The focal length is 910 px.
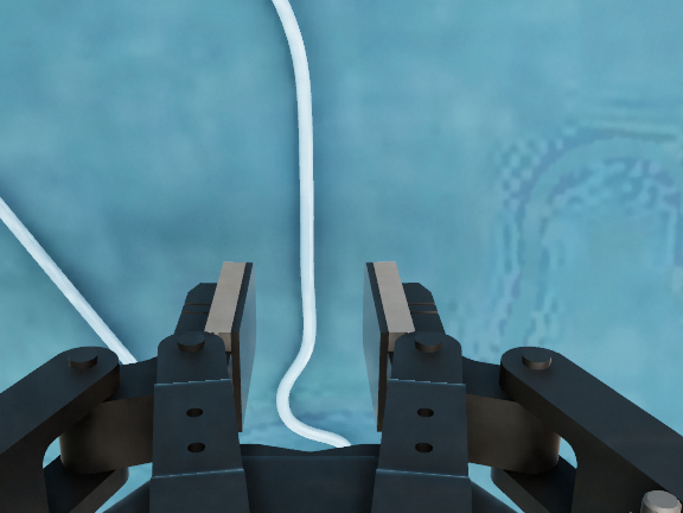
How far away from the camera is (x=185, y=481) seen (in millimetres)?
115

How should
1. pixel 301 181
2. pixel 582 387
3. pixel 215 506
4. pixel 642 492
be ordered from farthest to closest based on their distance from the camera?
1. pixel 301 181
2. pixel 582 387
3. pixel 642 492
4. pixel 215 506

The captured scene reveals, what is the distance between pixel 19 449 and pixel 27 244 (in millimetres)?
135

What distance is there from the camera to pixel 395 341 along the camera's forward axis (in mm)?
166

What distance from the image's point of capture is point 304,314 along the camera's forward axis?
0.27 meters

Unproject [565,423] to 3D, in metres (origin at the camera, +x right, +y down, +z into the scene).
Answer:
(0.035, 0.026, 0.146)

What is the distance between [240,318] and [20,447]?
0.05 meters

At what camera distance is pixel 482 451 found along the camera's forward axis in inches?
6.42

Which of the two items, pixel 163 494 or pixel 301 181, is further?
pixel 301 181

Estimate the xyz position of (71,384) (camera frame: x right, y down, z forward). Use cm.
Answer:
(-4.5, 2.1, 15.0)

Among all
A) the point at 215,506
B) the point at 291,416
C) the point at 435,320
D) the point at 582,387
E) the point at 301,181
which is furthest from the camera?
the point at 291,416

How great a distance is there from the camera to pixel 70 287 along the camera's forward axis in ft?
0.88

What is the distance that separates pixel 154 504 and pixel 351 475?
0.03 metres

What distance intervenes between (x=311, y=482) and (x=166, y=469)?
0.02m

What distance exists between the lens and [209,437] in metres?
0.13

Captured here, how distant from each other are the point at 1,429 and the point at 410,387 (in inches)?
2.48

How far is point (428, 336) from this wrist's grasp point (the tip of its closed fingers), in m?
0.04

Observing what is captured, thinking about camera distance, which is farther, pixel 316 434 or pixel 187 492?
pixel 316 434

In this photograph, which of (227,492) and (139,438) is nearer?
(227,492)

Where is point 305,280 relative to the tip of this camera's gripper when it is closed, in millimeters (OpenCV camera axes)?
(-3, -5, 65)

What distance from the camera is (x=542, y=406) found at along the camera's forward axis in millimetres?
150

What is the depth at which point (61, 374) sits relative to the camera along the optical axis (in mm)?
153

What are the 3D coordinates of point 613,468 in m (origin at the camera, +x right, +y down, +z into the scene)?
(0.040, 0.031, 0.137)

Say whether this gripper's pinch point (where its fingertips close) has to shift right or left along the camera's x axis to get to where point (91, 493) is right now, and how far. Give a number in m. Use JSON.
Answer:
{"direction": "left", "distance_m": 0.036}

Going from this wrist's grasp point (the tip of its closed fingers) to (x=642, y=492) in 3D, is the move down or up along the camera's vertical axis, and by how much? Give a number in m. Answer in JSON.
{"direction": "down", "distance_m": 0.021}

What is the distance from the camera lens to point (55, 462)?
0.534ft

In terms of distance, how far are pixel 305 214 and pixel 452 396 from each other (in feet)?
0.42
